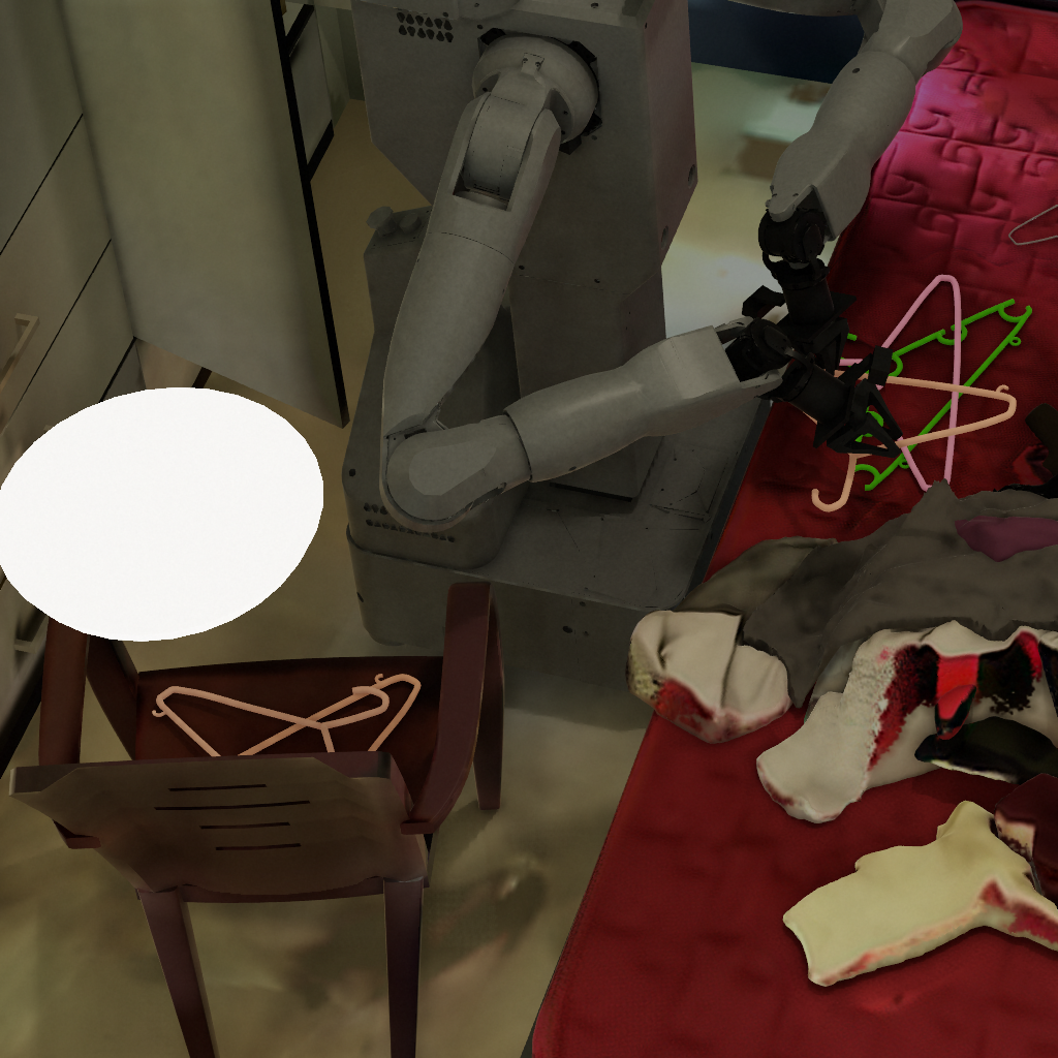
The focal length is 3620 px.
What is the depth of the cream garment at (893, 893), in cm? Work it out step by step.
Actual size ≈ 29.0 cm
Opposite edges: (789, 909), (1032, 872)
Apparent size = √((1032 - 789)² + (909 - 872)²) = 246 px
Depth = focal length × actual size / apparent size = 3620 × 29.0 / 246 = 426.7 cm
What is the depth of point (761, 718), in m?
4.505
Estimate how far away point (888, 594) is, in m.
4.466
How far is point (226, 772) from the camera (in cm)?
410.0
